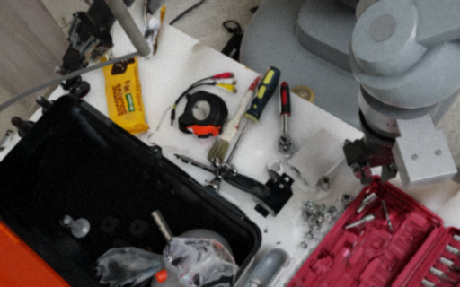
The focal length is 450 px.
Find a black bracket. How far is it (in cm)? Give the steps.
Pixel: (269, 201)
Endpoints: (257, 211), (287, 174)
Size in the image = sqrt((287 - 257)^2 + (211 - 174)^2) = 48 px
True size: about 8.2 cm
Distance from the camera = focal length * true size / size in the image = 450 * 8.2 / 48 = 76.9 cm
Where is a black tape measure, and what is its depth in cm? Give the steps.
Pixel: (211, 110)
Endpoints: (196, 138), (211, 93)
Size in the image = sqrt((211 - 196)^2 + (138 - 93)^2) = 47 px
True size: about 8.8 cm
Distance from the camera = focal length * true size / size in the image = 450 * 8.8 / 47 = 84.3 cm
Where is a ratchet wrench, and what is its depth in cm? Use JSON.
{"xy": [289, 149], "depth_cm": 77.0}
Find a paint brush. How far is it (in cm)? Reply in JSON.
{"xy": [225, 136], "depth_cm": 80.9}
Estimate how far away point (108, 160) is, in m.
0.843
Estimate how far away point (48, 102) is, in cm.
84.2
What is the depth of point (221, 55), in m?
0.895
